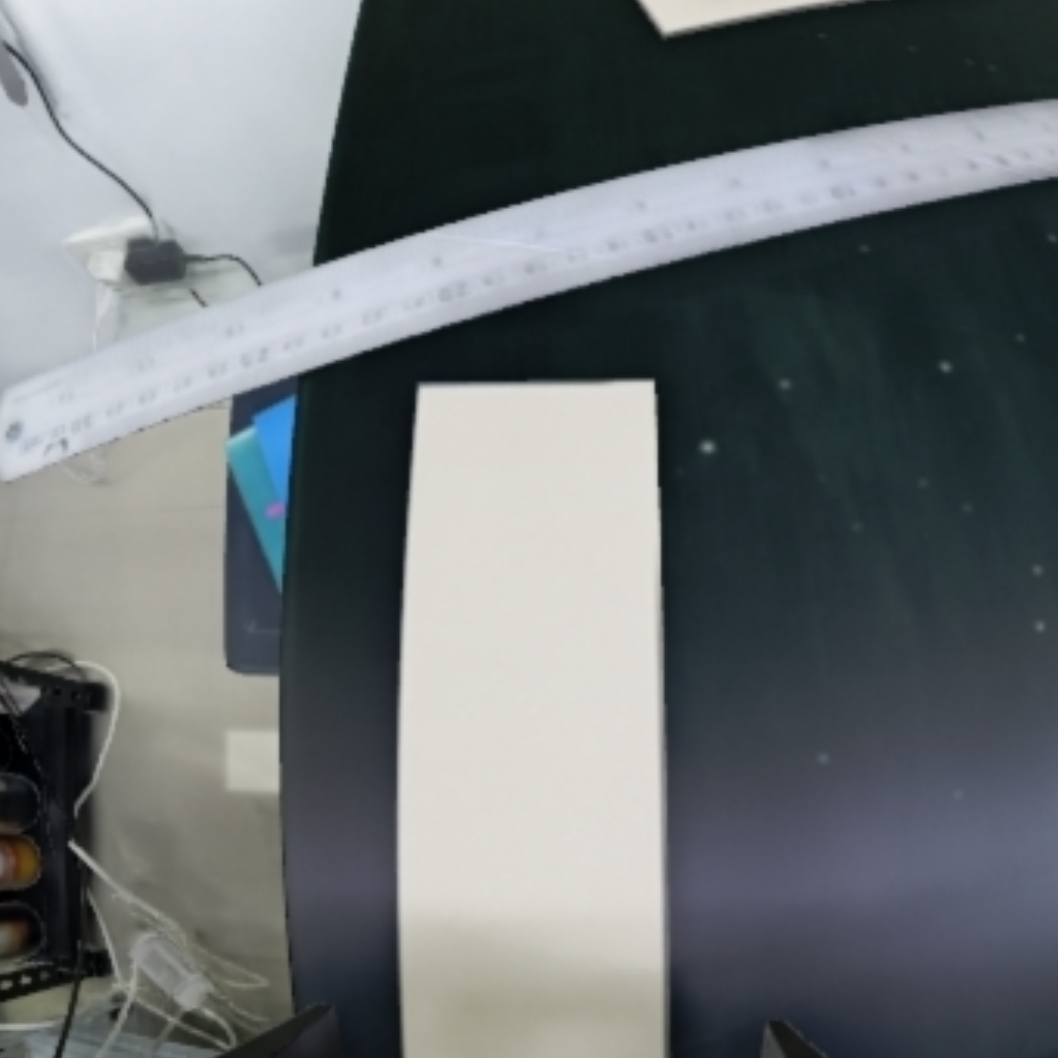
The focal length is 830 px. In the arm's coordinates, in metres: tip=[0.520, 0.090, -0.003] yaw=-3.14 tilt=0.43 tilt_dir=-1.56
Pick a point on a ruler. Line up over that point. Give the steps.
Ruler: at (290, 327)
Spot straight below the gripper: (555, 1018)
Error right in the image ≈ -0.066 m
Error up in the image ≈ 0.145 m
Image right, in the arm's axes = (cos(yaw), sin(yaw)) = (cos(-3.14), sin(-3.14)) = (-1.000, -0.002)
Image up, in the arm's axes = (-sin(yaw), cos(yaw)) = (0.002, -1.000)
Move = error right × image right + error up × image up = -0.066 × (-1.000, -0.002) + 0.145 × (0.002, -1.000) = (0.066, -0.145) m
Goal = tip + move = (0.520, 0.090) + (0.066, -0.145) = (0.586, -0.055) m
Length of the move = √(0.066² + (-0.145)²) = 0.159 m
Lined up to begin with (within 0.02 m)? 0.159 ≥ 0.02, so no
